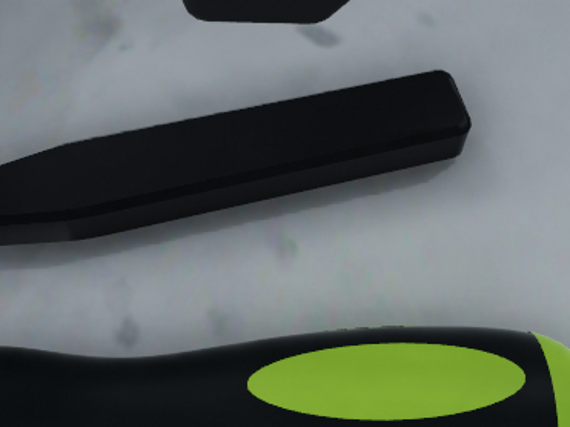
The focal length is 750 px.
camera to the spot at pixel (209, 119) distance pls
1) 0.087 metres
2) 0.142 metres
2
Has the spot at pixel (140, 403) got more than 0.04 metres of space between it and the camera?
1) No
2) Yes
2
Length of the straight line joining the spot at pixel (308, 350) and the spot at pixel (206, 195)?
1) 0.042 metres
2) 0.025 metres
1
Does the spot at pixel (328, 335) appear closer to the camera than the spot at pixel (206, 195) in this picture?
1) No
2) Yes
2
How far from the camera would you say the spot at pixel (394, 426) is?
1) 0.099 metres
2) 0.047 metres
1
